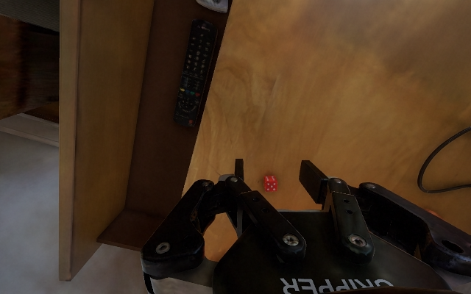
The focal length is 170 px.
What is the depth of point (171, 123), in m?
0.418
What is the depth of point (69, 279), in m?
0.341
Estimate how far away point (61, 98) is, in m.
0.231
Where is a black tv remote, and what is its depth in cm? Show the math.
Position in the image: (193, 65)
Opposite edges: (185, 126), (206, 21)
Size in the image = sqrt((206 - 185)^2 + (126 - 21)^2) = 107 px
Physical size ≈ 21.3 cm
Distance = focal length * physical size / size in the image = 170 * 21.3 / 107 = 33.8 cm
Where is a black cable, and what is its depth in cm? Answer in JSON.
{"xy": [424, 165], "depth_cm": 19.1}
